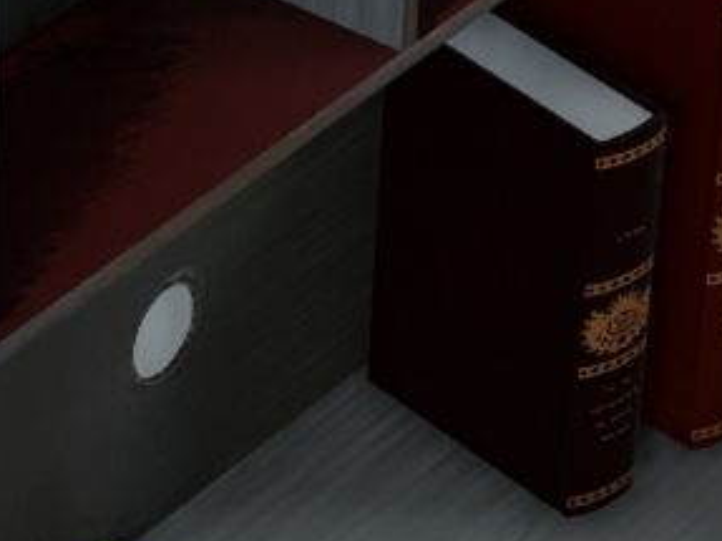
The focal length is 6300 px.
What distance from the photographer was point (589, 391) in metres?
3.108

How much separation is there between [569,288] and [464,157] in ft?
0.284

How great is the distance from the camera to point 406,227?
3.164 meters

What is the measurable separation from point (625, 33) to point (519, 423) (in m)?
0.204

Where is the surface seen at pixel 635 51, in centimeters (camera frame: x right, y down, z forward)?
(13.6, -10.8, 311.2)

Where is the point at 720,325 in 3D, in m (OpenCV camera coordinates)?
(0.181, 0.028, 3.162)

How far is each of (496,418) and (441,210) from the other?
0.112 meters

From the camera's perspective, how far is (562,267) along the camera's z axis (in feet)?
10.098

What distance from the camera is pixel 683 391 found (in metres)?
3.189

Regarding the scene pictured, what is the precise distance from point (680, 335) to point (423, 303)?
130 mm

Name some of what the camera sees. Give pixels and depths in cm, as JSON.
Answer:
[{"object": "dark maroon book", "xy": [501, 129], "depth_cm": 307.4}]

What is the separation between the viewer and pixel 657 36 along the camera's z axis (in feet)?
10.157

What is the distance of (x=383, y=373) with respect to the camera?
126.98 inches

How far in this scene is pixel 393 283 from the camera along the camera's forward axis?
125.58 inches

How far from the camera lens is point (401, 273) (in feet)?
10.438
